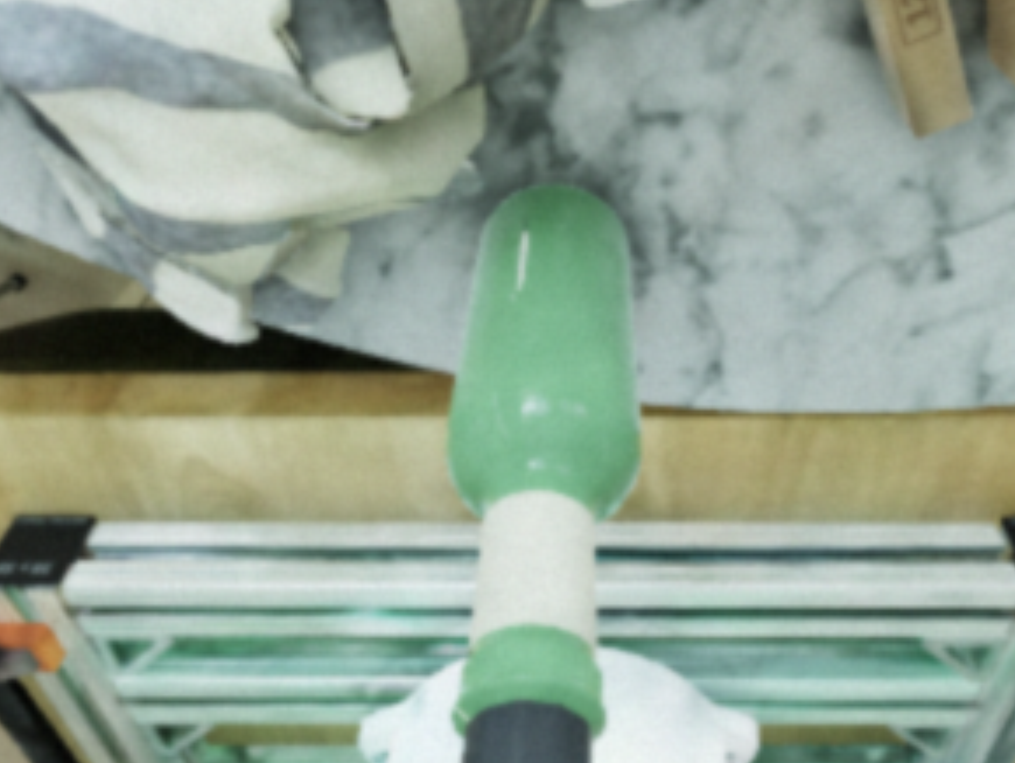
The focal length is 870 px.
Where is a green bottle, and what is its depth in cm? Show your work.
Location: (537, 358)
Endpoints: (444, 458), (639, 468)
Apparent size = sqrt((639 - 444)^2 + (468 - 458)^2) = 195 px
Real size: about 4.5 cm
Distance from the camera = focal length * real size / apparent size = 870 * 4.5 / 195 = 20.1 cm
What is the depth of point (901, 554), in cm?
40.6
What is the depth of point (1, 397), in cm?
38.3
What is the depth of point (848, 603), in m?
0.39
